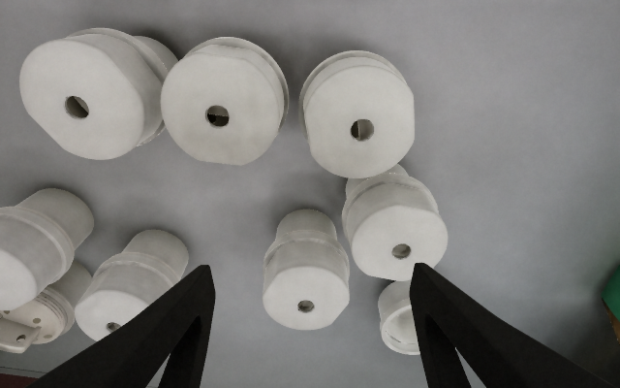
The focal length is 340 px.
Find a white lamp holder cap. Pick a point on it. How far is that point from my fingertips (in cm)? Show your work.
Where the fingertips would meet: pixel (312, 278), depth ≈ 10.9 cm
White lamp holder cap: pixel (409, 215), depth ≈ 15.4 cm
Ahead = object depth - fingertip depth = 15.4 - 10.9 = 4.5 cm
Right of the fingertips ≈ 4.4 cm
Down from the fingertips ≈ -1.7 cm
Distance = sqrt(ahead^2 + right^2 + down^2) = sqrt(4.5^2 + 4.4^2 + (-1.7)^2) = 6.5 cm
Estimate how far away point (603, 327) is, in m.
0.278
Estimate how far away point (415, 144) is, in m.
0.203
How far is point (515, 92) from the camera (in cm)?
18.9
